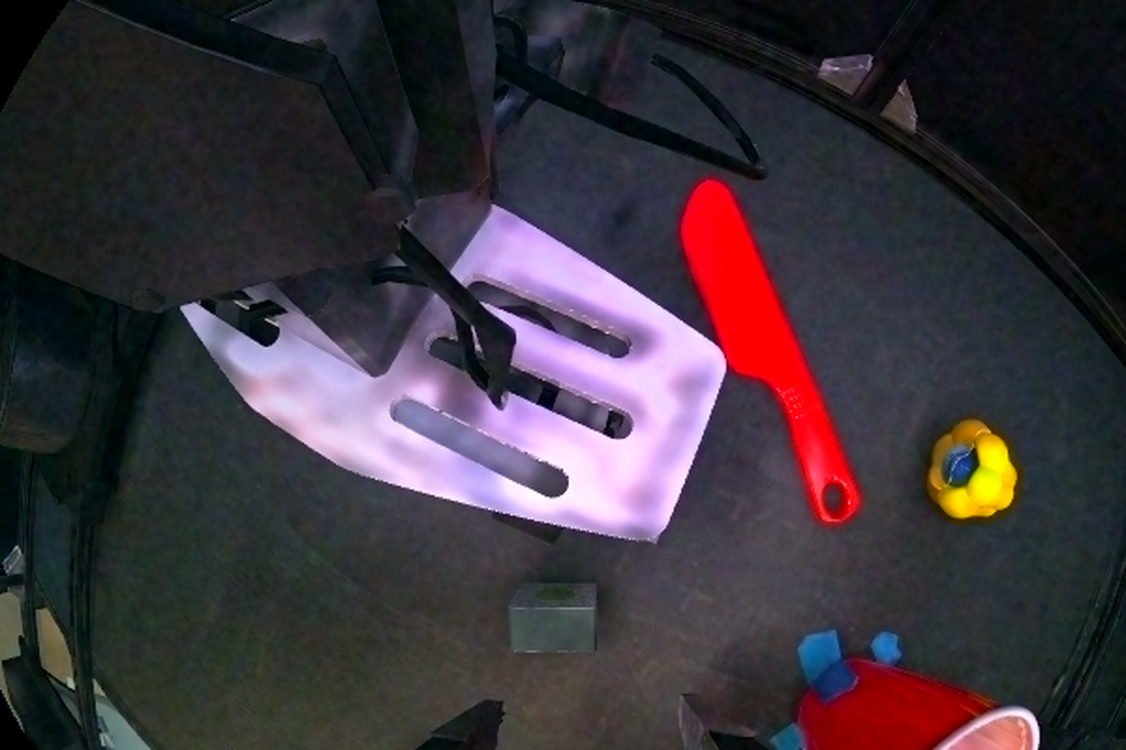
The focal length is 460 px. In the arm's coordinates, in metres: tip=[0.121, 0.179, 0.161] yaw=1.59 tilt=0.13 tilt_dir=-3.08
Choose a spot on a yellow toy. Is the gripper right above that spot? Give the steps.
Yellow toy: pixel (967, 490)
Spot straight below the gripper: (595, 626)
Error right in the image ≈ 0.187 m
Error up in the image ≈ 0.064 m
Image right, in the arm's axes = (cos(yaw), sin(yaw)) = (cos(1.59), sin(1.59)) = (-0.019, 1.000)
Image up, in the arm's axes = (-sin(yaw), cos(yaw)) = (-1.000, -0.019)
Move = error right × image right + error up × image up = 0.187 × (-0.019, 1.000) + 0.064 × (-1.000, -0.019) = (-0.068, 0.186) m
New position = tip + move = (0.121, 0.179) + (-0.068, 0.186) = (0.053, 0.365) m
Length of the move = √((-0.068)² + 0.186²) = 0.198 m
Lined up (within 0.02 m)? 0.198 ≥ 0.02, so no
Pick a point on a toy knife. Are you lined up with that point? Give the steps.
Toy knife: pixel (777, 362)
Spot straight below the gripper: (595, 626)
Error right in the image ≈ 0.091 m
Error up in the image ≈ 0.132 m
Image right, in the arm's axes = (cos(yaw), sin(yaw)) = (cos(1.59), sin(1.59)) = (-0.019, 1.000)
Image up, in the arm's axes = (-sin(yaw), cos(yaw)) = (-1.000, -0.019)
Move = error right × image right + error up × image up = 0.091 × (-0.019, 1.000) + 0.132 × (-1.000, -0.019) = (-0.134, 0.088) m
New position = tip + move = (0.121, 0.179) + (-0.134, 0.088) = (-0.013, 0.267) m
Length of the move = √((-0.134)² + 0.088²) = 0.160 m
Lined up (within 0.02 m)? 0.160 ≥ 0.02, so no
